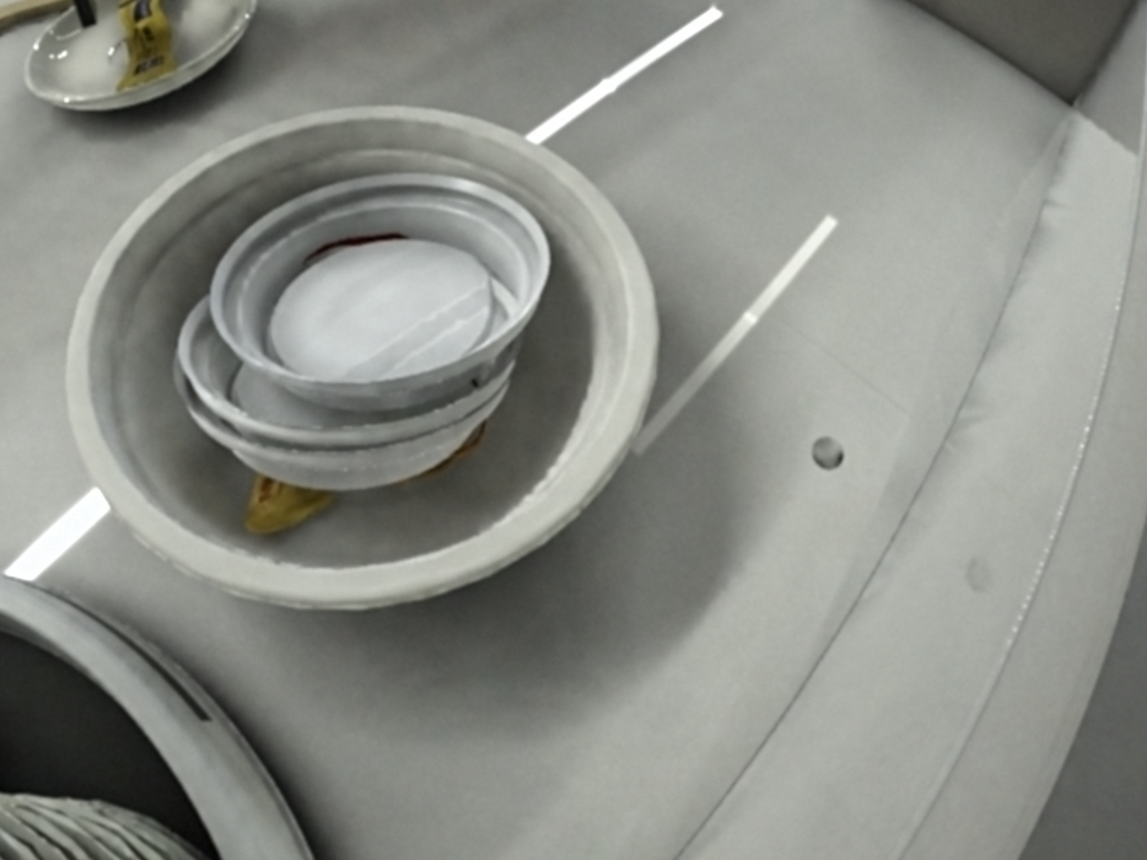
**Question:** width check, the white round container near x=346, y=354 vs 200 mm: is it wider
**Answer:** no

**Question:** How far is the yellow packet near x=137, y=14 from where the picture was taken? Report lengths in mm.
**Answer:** 318

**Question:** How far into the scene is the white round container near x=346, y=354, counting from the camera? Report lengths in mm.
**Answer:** 199

